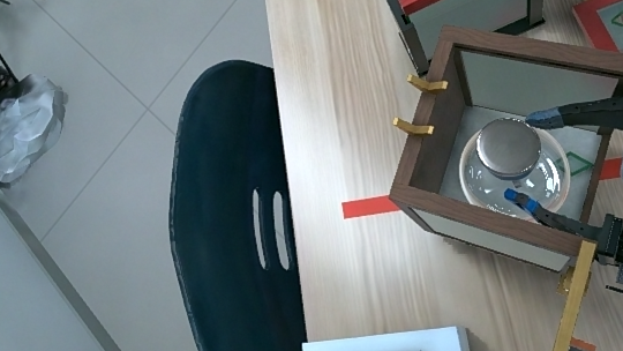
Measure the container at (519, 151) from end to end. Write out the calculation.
Real span ~ 4.8 cm
Edge pixels: (486, 124), (532, 170)
Span in the image = sqrt((532 - 486)**2 + (170 - 124)**2) = 65 px
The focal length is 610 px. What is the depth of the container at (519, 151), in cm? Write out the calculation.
Depth = focal length * real span / span in the image = 610 * 4.8 / 65 = 45.0 cm
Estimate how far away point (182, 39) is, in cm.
181.1
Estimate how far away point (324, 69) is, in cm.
80.3
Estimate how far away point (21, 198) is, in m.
1.897
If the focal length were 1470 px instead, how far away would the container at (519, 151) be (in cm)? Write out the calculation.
Depth = focal length * real span / span in the image = 1470 * 4.8 / 65 = 108.6 cm
